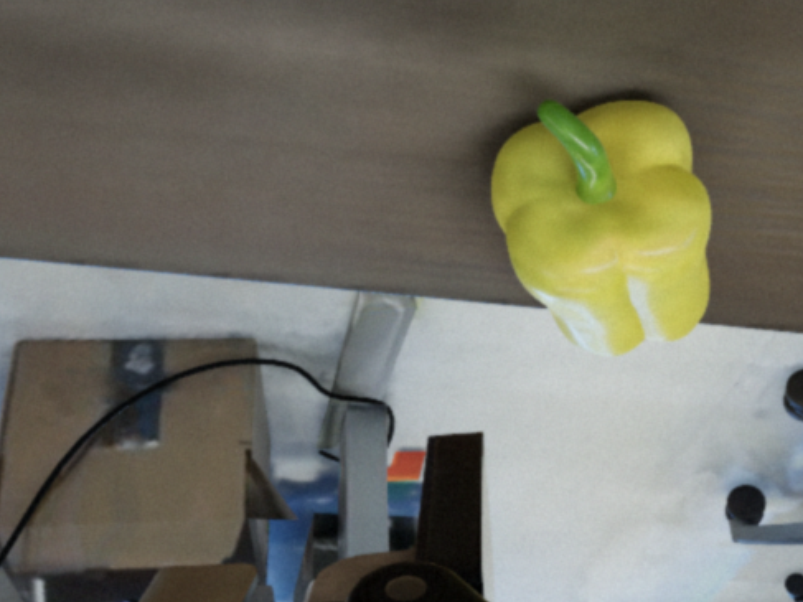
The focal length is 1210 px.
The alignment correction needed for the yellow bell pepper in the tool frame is 0.9cm left and 0.7cm up.
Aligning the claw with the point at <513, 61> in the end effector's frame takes 2.9cm left and 4.1cm up.
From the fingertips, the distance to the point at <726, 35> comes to 12.0cm.
